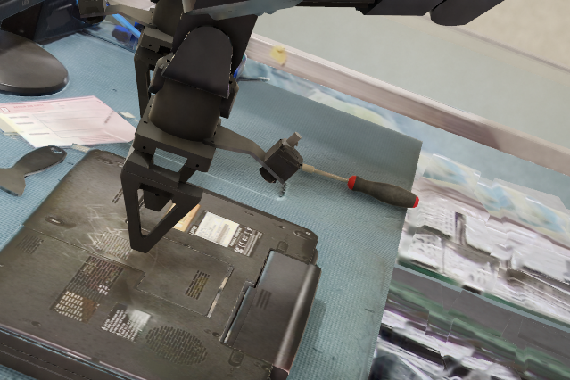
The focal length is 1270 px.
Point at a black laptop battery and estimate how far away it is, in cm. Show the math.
Pixel: (266, 331)
Opposite edges: (242, 301), (304, 330)
Size in the image = √((304 − 242)² + (330 − 301)²) = 68 px
Real size ≈ 5.9 cm
Depth = focal length × real size / size in the image = 1270 × 5.9 / 68 = 110.2 cm
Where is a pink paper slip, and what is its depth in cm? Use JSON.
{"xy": [37, 119], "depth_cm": 136.2}
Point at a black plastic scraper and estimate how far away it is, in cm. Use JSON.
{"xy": [46, 156], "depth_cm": 128.4}
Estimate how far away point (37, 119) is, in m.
1.36
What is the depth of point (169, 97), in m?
1.03
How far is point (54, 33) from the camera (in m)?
1.61
